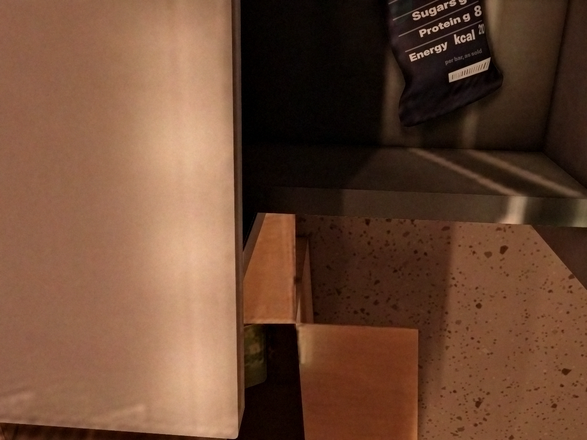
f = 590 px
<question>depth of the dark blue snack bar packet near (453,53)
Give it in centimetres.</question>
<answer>about 36.5 centimetres</answer>
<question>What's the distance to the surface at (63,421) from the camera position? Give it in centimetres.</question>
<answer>about 22.1 centimetres</answer>
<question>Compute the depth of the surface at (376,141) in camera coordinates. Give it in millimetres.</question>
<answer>about 407 millimetres</answer>
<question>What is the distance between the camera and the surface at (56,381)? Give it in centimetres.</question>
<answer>about 21.4 centimetres</answer>
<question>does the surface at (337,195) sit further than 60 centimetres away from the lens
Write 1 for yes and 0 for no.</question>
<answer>0</answer>
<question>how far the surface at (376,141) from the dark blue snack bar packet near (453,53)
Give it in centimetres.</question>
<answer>about 7.7 centimetres</answer>
